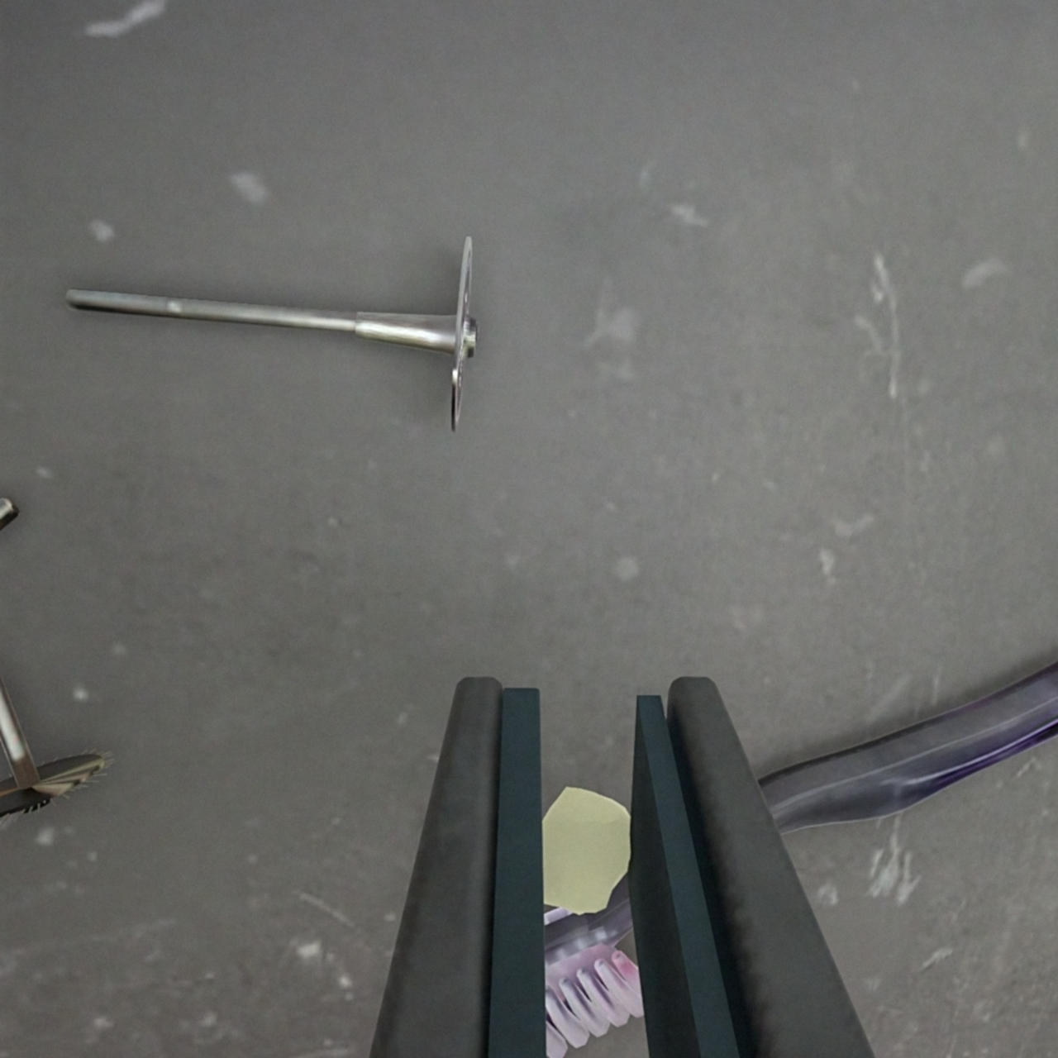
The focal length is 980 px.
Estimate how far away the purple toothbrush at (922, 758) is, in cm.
14.4
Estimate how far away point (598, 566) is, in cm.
13.5
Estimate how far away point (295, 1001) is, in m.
0.142
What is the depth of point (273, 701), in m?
0.130
